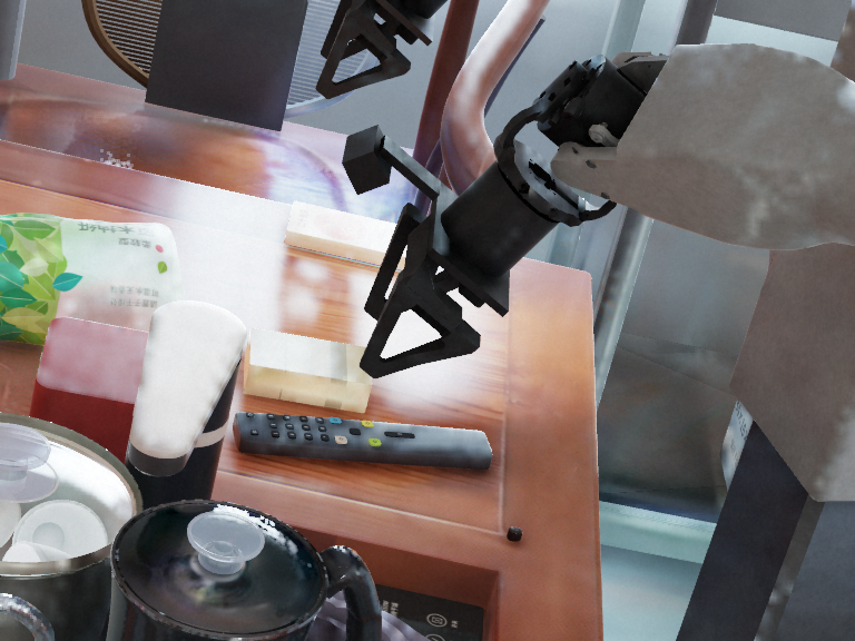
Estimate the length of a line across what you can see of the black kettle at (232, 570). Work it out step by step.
True size ≈ 14.2 cm
Edges: (112, 570), (368, 570)
Size in pixels = 368 - 112 = 256 px
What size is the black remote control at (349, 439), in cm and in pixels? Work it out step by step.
True size ≈ 18.2 cm
Edges: (232, 431), (491, 450)
Size in pixels = √((491 - 232)² + (450 - 431)²) = 260 px
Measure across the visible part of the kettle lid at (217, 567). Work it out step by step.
True size ≈ 10.9 cm
Edges: (119, 548), (319, 588)
Size in pixels = √((319 - 119)² + (588 - 548)²) = 204 px
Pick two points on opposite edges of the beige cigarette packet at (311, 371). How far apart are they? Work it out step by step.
True size ≈ 9.0 cm
Edges: (244, 360), (371, 381)
Size in pixels = √((371 - 244)² + (381 - 360)²) = 129 px
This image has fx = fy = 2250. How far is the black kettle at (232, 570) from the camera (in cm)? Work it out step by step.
Depth = focal length · true size / size in pixels = 2250 · 14.2 / 256 = 124.8 cm
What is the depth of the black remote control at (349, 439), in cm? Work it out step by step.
Depth = focal length · true size / size in pixels = 2250 · 18.2 / 260 = 157.5 cm
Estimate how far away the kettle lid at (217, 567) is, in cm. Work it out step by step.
Depth = focal length · true size / size in pixels = 2250 · 10.9 / 204 = 120.2 cm
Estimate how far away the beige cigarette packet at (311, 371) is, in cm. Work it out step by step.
Depth = focal length · true size / size in pixels = 2250 · 9.0 / 129 = 157.0 cm
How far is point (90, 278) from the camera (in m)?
1.55
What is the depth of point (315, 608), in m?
1.19
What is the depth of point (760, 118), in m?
1.30
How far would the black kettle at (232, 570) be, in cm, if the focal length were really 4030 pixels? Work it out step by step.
Depth = focal length · true size / size in pixels = 4030 · 14.2 / 256 = 223.5 cm
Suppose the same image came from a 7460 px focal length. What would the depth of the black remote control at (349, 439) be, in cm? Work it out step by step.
Depth = focal length · true size / size in pixels = 7460 · 18.2 / 260 = 522.2 cm
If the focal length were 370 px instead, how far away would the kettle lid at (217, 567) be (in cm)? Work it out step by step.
Depth = focal length · true size / size in pixels = 370 · 10.9 / 204 = 19.8 cm
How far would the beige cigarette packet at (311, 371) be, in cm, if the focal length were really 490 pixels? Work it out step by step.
Depth = focal length · true size / size in pixels = 490 · 9.0 / 129 = 34.2 cm
